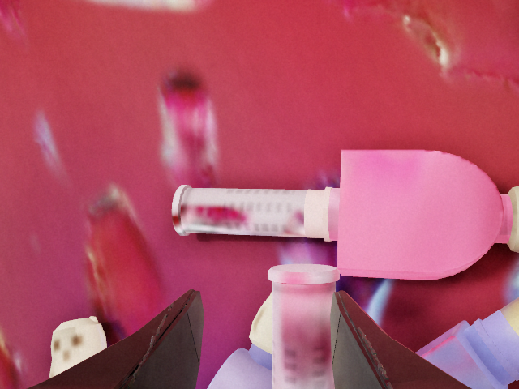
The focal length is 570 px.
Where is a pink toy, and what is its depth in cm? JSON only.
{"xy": [424, 232], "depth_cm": 22.0}
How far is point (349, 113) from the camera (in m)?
0.27
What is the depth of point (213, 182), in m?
0.27
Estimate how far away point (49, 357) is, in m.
0.27
